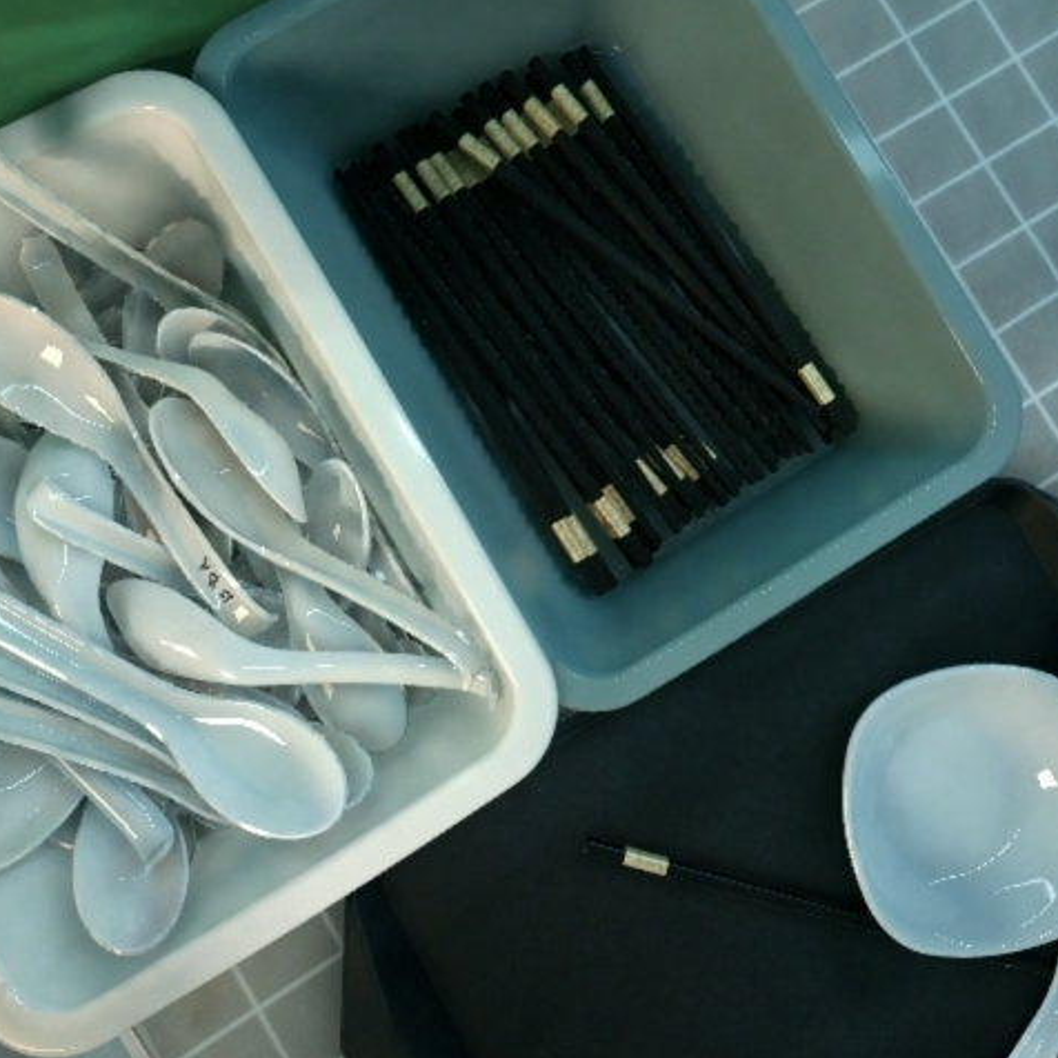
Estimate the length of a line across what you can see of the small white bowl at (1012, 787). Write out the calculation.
Actual span ≈ 12.8 cm
Edges: (954, 666), (1002, 953)
Span in pixels = √((1002 - 954)² + (953 - 666)²) = 291 px
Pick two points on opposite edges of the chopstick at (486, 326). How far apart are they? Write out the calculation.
Actual span ≈ 23.6 cm
Edges: (361, 160), (655, 551)
Span in pixels = √((655 - 361)² + (551 - 160)²) = 489 px
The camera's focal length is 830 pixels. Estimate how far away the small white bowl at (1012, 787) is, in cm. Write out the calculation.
Distance from the camera = focal length · actual span / span in pixels = 830 · 12.8 / 291 = 36.5 cm
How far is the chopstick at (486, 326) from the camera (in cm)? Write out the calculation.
Distance from the camera = focal length · actual span / span in pixels = 830 · 23.6 / 489 = 40.1 cm
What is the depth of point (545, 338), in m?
0.397
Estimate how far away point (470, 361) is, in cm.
39.2
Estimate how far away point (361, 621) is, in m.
0.365
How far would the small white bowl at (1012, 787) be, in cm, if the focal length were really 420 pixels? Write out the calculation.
Distance from the camera = focal length · actual span / span in pixels = 420 · 12.8 / 291 = 18.5 cm
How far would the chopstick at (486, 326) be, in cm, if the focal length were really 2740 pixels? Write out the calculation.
Distance from the camera = focal length · actual span / span in pixels = 2740 · 23.6 / 489 = 132.2 cm
